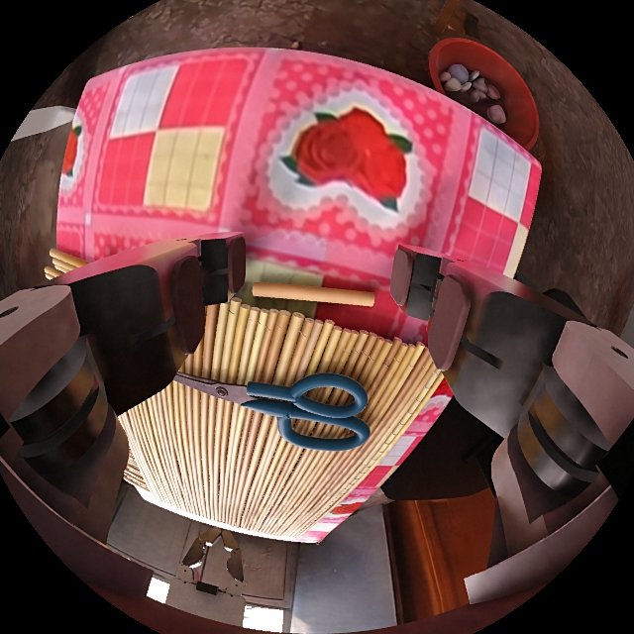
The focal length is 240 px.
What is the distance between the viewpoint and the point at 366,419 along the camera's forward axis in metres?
0.201

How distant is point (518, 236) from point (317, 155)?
6.79 inches

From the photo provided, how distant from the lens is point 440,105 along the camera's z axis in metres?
0.111

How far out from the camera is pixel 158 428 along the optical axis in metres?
0.217

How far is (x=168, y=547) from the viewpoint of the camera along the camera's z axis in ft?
2.212

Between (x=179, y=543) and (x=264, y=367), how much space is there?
1437 mm

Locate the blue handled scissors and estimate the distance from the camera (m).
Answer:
[230, 392], 0.179 m

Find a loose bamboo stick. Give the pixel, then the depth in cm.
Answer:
(314, 295), 16.0 cm

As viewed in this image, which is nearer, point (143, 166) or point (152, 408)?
point (143, 166)

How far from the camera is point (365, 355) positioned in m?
0.173

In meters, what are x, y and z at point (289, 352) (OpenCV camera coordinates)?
(-0.019, 0.025, 0.172)

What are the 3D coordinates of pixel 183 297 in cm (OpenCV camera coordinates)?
(-3.8, -0.5, 6.2)

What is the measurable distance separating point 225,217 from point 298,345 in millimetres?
103

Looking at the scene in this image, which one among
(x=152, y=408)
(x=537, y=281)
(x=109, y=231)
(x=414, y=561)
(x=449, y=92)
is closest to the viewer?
(x=109, y=231)

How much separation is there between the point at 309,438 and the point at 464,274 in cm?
19.1

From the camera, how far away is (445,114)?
0.372 ft

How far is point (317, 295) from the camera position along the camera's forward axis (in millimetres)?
160

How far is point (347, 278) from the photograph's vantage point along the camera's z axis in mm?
165

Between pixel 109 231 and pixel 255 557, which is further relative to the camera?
pixel 255 557
